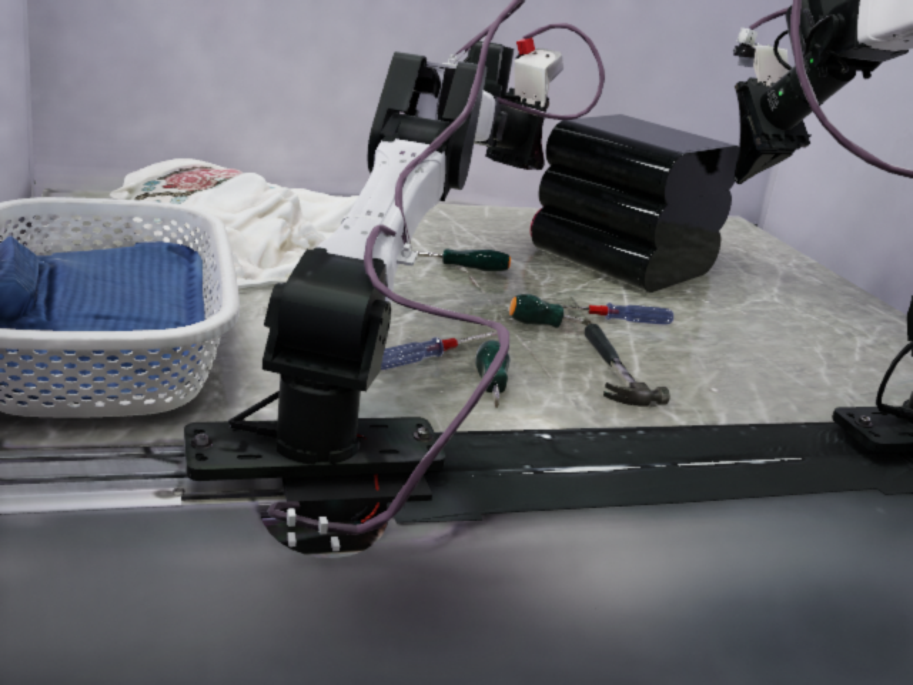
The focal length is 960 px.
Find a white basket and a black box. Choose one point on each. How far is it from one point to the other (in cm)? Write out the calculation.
White basket: at (216, 290), depth ~ 92.6 cm
Black box: at (598, 190), depth ~ 126.2 cm
Difference across the image ~ 44.3 cm
Depth difference = 126.2 - 92.6 = 33.6 cm
Straight-line distance = sqrt(difference across the image**2 + depth difference**2) = sqrt(44.3**2 + 33.6**2) = 55.6 cm
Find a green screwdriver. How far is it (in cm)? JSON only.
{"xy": [539, 308], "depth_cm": 109.6}
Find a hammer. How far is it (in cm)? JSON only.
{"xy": [607, 353], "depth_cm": 103.3}
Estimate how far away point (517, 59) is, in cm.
127.9
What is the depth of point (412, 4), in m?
1.41
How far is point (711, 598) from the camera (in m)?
0.69
